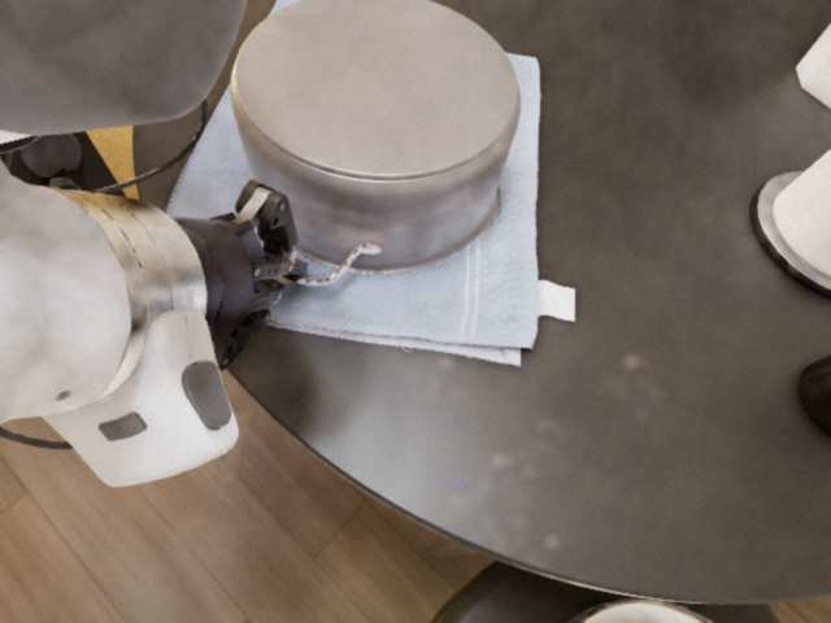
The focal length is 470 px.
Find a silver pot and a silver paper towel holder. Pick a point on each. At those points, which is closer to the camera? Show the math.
Silver pot: pixel (414, 85), depth ~ 37.7 cm
Silver paper towel holder: pixel (777, 251), depth ~ 46.9 cm
Compare the depths: 37.7 < 46.9
Answer: silver pot
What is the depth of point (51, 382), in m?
0.155
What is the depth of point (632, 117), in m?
0.562
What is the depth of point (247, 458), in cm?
104.6
